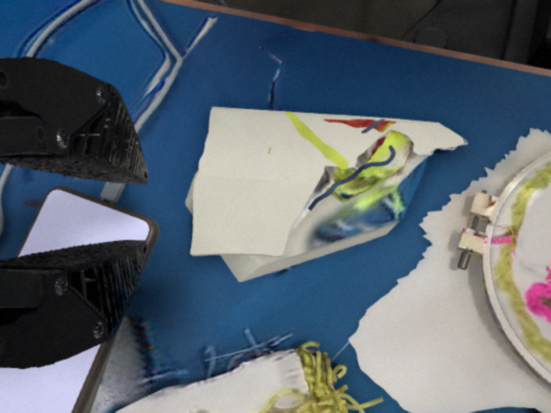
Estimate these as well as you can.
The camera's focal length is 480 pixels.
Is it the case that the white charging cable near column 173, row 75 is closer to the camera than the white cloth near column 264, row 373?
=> No
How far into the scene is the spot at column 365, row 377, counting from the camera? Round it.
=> Approximately 0.28 metres
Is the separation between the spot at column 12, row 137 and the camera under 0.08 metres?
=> No
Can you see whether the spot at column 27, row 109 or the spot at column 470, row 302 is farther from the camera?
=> The spot at column 470, row 302
